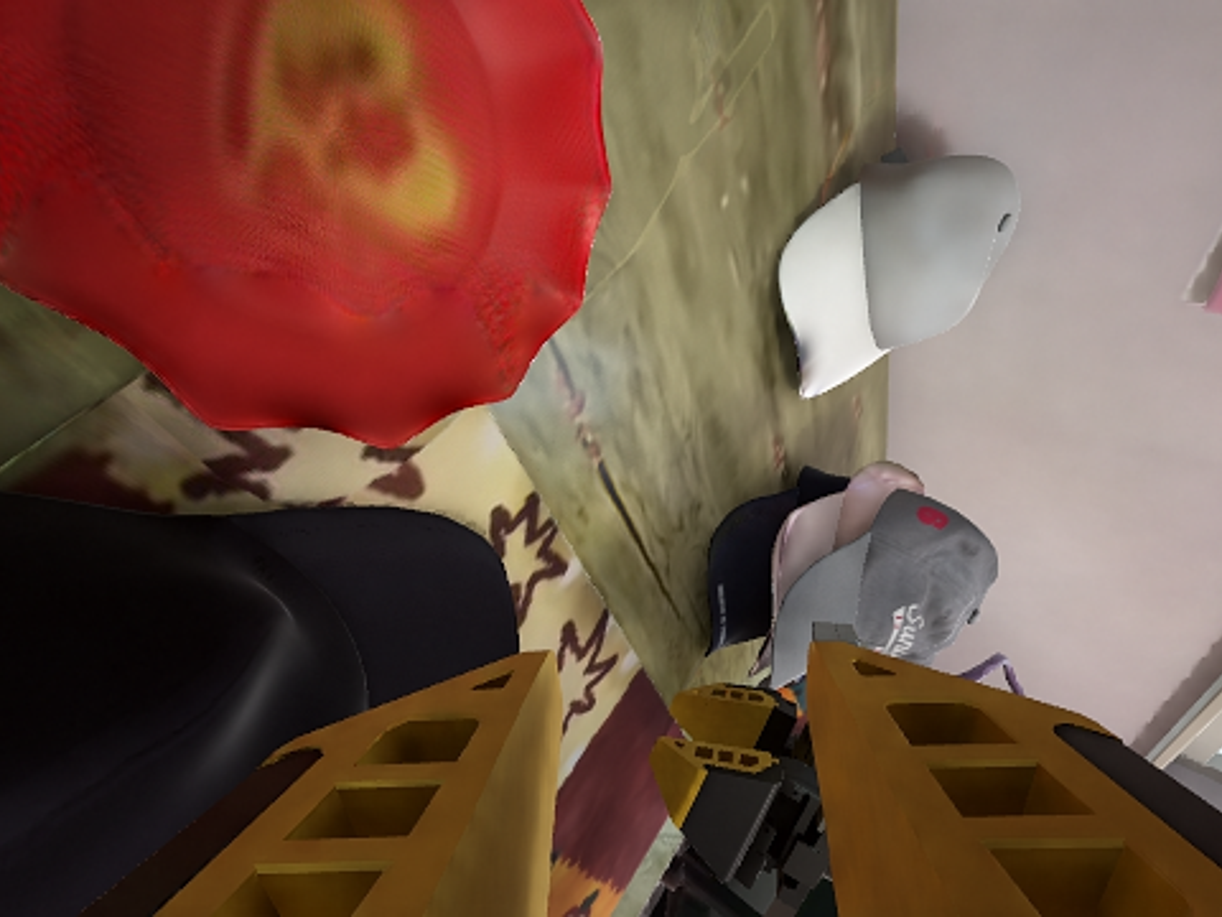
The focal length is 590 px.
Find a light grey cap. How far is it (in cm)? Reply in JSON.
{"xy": [874, 261], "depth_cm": 46.8}
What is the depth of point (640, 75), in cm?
29.8
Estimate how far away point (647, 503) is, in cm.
41.2
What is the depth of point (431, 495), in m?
0.27
